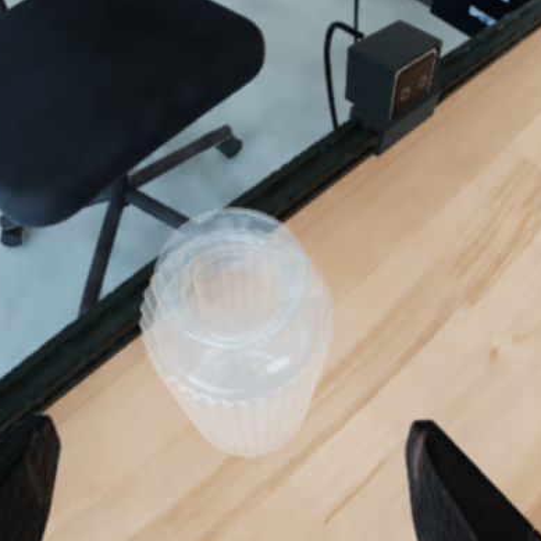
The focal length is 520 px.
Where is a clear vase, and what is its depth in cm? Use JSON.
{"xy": [235, 359], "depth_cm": 12.7}
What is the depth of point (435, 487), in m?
0.082
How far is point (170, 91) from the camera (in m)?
0.666
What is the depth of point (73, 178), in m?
0.603
